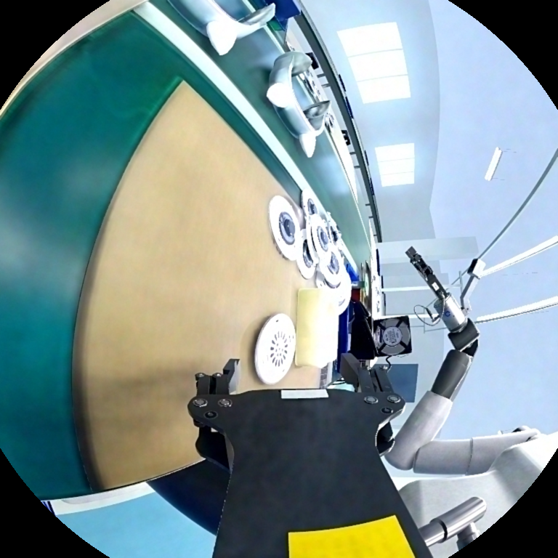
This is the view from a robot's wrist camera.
From the viewpoint of this photo, the pale rectangular block at (320,332) is 32 centimeters away.
The estimated depth of the cat ear headphones at (280,99) from the camera is 29 centimeters.
Of the black fan at (385,329) and the spot at (108,177), nearest the camera position is the spot at (108,177).
The white disc at (276,352) lies at roughly 26 centimeters from the camera.
Judging by eye, the spot at (88,362) is 9 centimeters from the camera.
